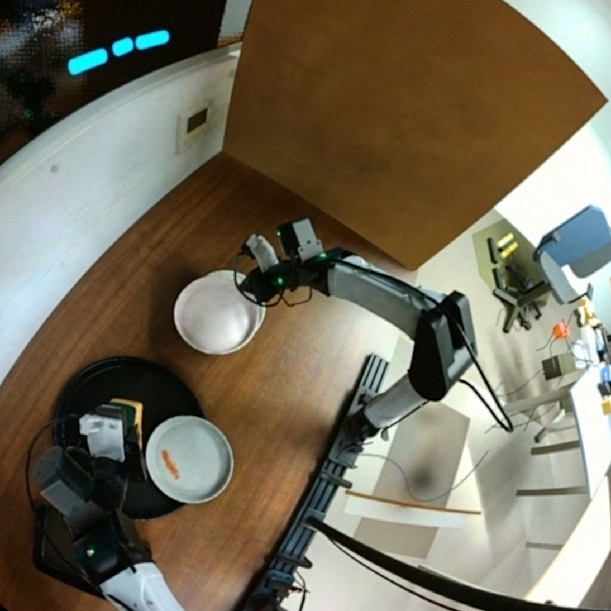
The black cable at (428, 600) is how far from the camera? 230 millimetres
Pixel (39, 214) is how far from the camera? 391 millimetres
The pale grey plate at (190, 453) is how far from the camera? 557 millimetres
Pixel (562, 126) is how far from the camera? 402 millimetres
